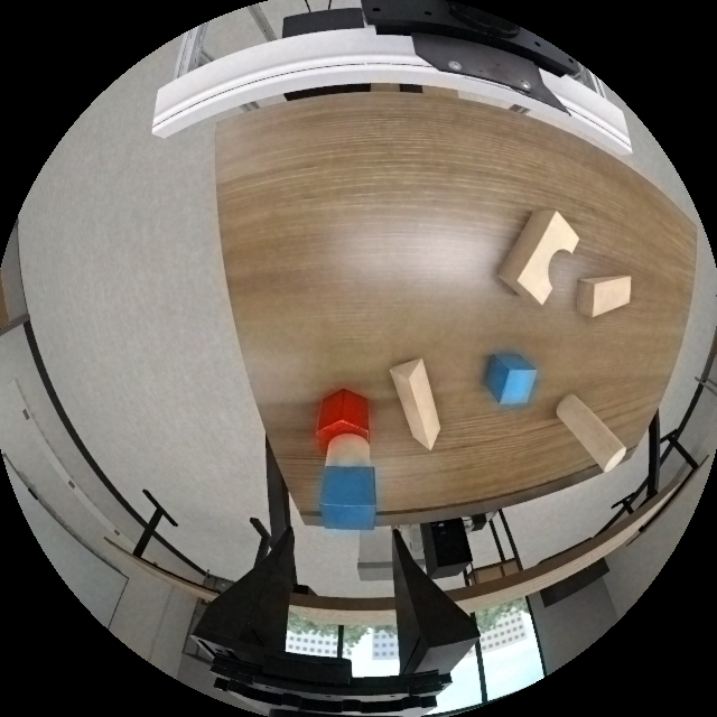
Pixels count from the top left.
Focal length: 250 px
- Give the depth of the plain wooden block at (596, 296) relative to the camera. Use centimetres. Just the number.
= 14.0
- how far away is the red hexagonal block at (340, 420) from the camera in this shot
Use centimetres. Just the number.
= 16.6
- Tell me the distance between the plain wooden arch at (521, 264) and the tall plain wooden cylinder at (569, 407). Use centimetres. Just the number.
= 16.5
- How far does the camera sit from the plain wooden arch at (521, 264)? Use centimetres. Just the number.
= 13.3
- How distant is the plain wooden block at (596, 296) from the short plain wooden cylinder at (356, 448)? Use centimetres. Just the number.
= 22.7
